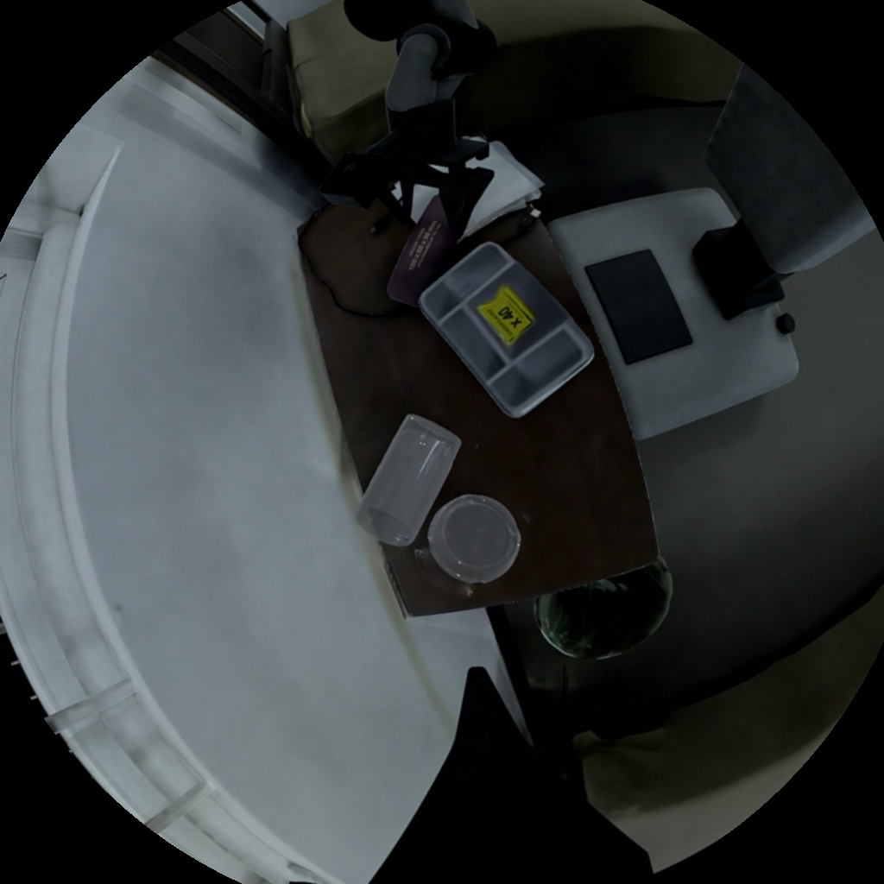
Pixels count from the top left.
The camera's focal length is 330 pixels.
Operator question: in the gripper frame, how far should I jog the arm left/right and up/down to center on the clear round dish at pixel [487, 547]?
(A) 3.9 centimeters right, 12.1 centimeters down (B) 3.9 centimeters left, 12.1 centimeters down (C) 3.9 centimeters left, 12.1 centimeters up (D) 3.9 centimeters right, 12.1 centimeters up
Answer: (A)
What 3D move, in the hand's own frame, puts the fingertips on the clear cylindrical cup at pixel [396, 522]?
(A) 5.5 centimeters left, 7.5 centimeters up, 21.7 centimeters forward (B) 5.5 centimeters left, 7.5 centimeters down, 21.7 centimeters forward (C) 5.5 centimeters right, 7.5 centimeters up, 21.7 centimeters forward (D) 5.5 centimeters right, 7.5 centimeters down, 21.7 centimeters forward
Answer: (B)
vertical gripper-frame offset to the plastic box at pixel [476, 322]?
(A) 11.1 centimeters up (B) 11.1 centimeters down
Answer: (A)
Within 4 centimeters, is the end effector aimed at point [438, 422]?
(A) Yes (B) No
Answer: (A)
